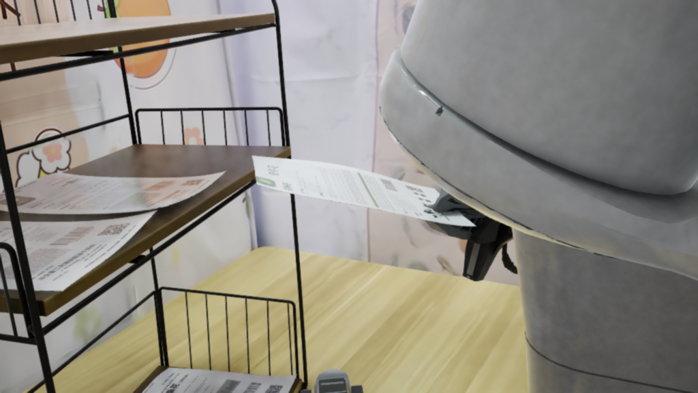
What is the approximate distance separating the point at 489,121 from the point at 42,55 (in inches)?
10.46

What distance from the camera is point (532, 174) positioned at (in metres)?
0.192

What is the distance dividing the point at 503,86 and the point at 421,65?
32 mm

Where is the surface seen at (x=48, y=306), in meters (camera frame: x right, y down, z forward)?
(-0.163, 0.059, 0.372)

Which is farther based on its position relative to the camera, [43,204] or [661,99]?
[43,204]

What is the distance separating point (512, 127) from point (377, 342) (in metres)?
0.745

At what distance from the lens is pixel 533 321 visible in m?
0.403

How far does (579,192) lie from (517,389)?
0.653 metres

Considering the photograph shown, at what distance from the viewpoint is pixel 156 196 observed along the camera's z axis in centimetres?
54.6

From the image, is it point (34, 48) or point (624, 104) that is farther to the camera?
point (34, 48)

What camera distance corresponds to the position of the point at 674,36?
174 millimetres

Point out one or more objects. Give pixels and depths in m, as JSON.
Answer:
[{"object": "white seed packet", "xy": [28, 198], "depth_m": 0.554}, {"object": "rack", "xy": [86, 32], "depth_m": 0.424}]

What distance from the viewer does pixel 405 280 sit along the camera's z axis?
1094 millimetres

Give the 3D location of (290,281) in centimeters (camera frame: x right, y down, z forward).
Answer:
(-9.6, 13.8, 111.2)

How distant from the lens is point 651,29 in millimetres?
174

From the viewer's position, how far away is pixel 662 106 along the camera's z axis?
0.184m

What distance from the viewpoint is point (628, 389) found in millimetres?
379

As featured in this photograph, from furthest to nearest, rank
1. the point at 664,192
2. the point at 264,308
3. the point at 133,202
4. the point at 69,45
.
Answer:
the point at 264,308 > the point at 133,202 > the point at 69,45 > the point at 664,192
